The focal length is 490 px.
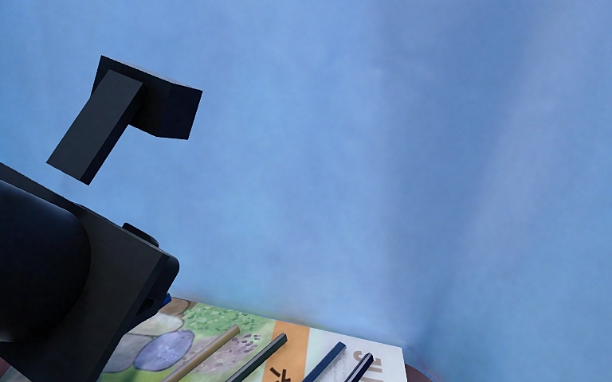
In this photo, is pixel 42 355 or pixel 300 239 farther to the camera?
pixel 300 239

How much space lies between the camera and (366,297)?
1.191 feet

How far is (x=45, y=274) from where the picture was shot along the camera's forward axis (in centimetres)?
17.4

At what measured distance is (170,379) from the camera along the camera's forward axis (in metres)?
0.289

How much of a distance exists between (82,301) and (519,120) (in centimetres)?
26.7

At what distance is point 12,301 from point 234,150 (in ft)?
0.581

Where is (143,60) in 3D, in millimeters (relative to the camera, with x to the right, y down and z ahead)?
(-101, -81, 302)

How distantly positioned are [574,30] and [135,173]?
0.290m

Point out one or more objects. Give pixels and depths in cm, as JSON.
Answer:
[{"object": "dark blue striped pencil", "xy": [329, 356], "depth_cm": 33.2}, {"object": "natural wood pencil", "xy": [177, 376], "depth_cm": 29.4}, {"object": "dark navy pencil", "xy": [365, 364], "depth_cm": 33.4}]

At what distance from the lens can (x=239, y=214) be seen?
340mm

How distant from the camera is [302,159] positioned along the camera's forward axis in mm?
319

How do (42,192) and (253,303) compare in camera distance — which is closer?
(42,192)

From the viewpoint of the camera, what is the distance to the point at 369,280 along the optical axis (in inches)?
14.03

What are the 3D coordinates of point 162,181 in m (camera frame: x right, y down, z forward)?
(-0.098, -0.006, 0.333)

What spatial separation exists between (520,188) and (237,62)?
7.77 inches

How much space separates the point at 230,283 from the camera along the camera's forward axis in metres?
0.366

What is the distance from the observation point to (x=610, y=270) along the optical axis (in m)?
0.222

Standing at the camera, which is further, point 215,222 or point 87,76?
point 215,222
